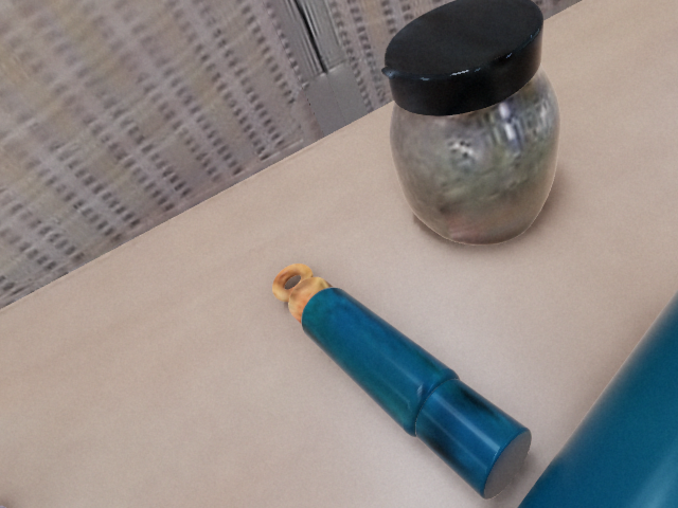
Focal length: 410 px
Check which of the surface at (207, 375) and the glass jar near (489, 155) is farther from the camera. surface at (207, 375)
Check which of the surface at (636, 413) and the surface at (446, 255) is farther from the camera. surface at (446, 255)
Check which of the surface at (273, 382) and the surface at (664, 328) is farther from the camera. surface at (273, 382)
Please report the distance between the lens and the surface at (424, 331). Give it in metres. Leave out the unit. 0.206
From where this photo was taken, how far away is the surface at (164, 435) (metres)? Leave out the unit. 0.226
I'm wondering how far the glass jar near (489, 155) is from the surface at (664, 328). Give it in metres. Leave out the unit. 0.093
